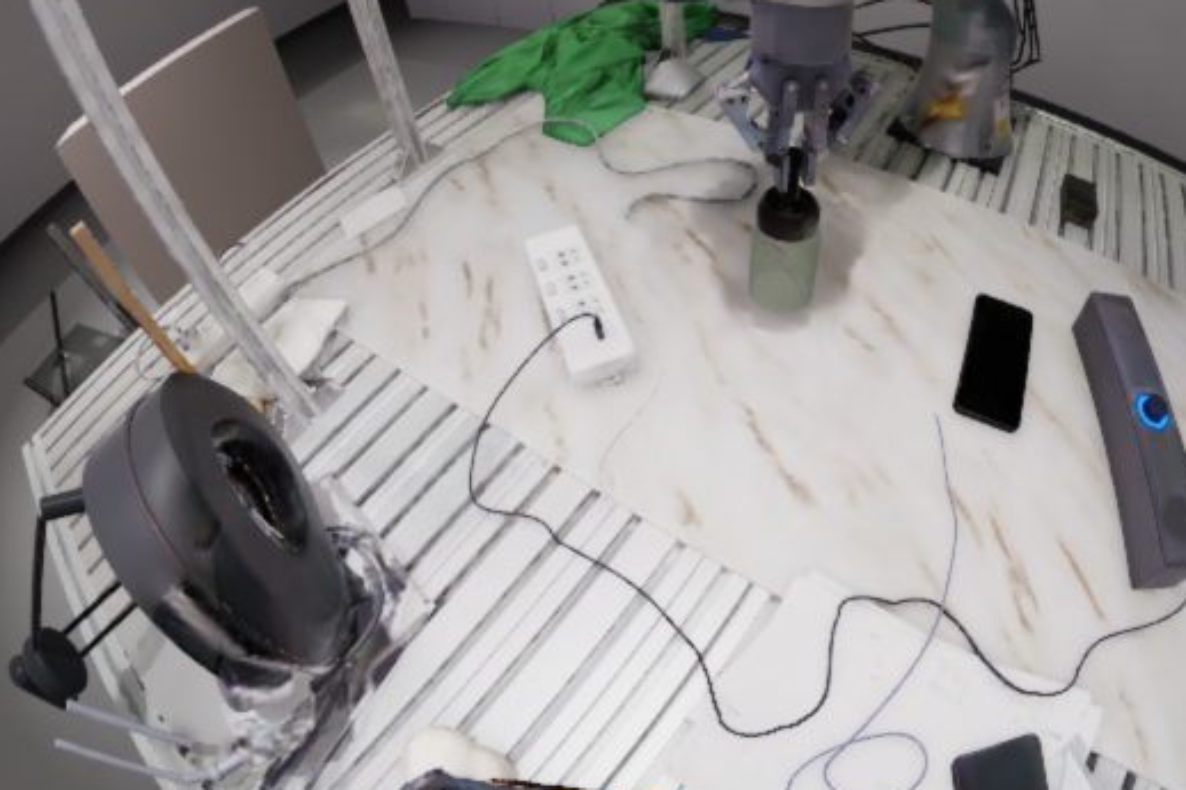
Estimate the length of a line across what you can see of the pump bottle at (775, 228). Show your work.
Actual span ≈ 6.4 cm
Edge pixels: (751, 227), (821, 232)
Span in the image = sqrt((821 - 751)^2 + (232 - 227)^2) = 70 px
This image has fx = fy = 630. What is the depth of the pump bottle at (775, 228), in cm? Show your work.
Distance = focal length * actual span / span in the image = 630 * 6.4 / 70 = 57.6 cm
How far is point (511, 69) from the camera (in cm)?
104.3
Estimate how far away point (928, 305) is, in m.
0.627
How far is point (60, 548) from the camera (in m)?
0.531
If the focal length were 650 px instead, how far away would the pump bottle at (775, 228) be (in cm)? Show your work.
Distance = focal length * actual span / span in the image = 650 * 6.4 / 70 = 59.4 cm
